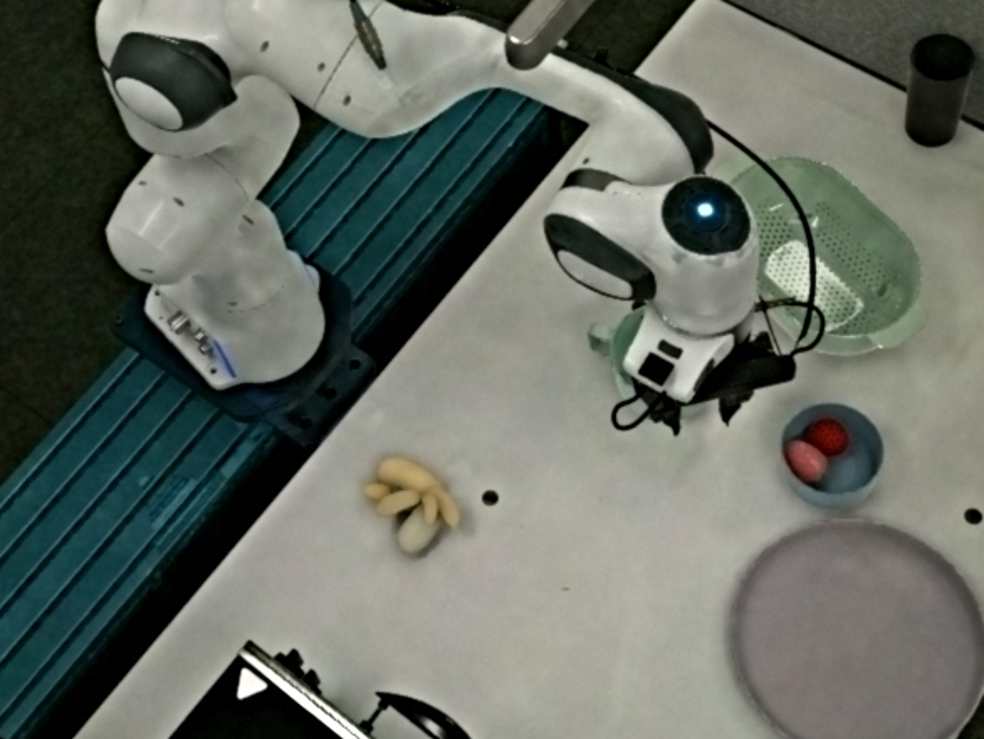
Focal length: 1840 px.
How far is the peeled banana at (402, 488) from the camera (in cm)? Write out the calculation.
Physical size ≈ 10.7 cm
Edge pixels: (383, 460), (433, 535)
Apparent size = √((433 - 383)² + (535 - 460)²) = 90 px
Distance = focal length × physical size / apparent size = 1840 × 10.7 / 90 = 218.8 cm
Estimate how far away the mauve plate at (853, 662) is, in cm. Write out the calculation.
Physical size ≈ 26.9 cm
Edge pixels: (765, 549), (953, 737)
Apparent size = √((953 - 765)² + (737 - 549)²) = 266 px
Distance = focal length × physical size / apparent size = 1840 × 26.9 / 266 = 186.1 cm
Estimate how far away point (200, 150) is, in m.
1.79
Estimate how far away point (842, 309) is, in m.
2.21
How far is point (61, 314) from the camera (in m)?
3.04
